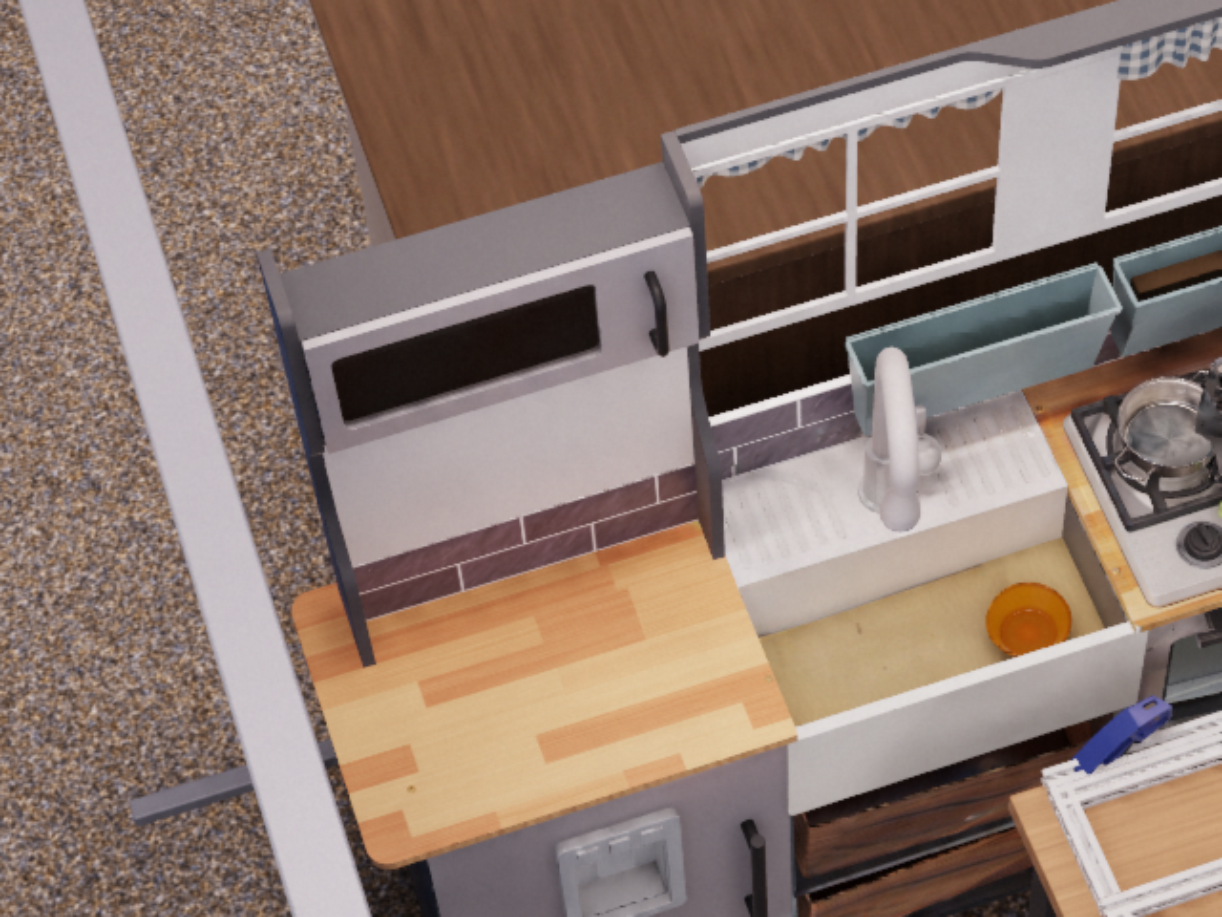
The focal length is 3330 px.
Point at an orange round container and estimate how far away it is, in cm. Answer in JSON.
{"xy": [1030, 610], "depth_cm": 310.5}
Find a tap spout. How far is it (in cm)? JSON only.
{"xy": [902, 511], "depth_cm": 287.1}
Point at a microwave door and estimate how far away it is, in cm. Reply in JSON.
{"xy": [442, 339], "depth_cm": 265.2}
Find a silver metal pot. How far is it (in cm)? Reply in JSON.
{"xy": [1156, 428], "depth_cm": 306.3}
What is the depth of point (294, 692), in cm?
206.7
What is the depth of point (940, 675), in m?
3.08
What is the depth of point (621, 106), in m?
3.16
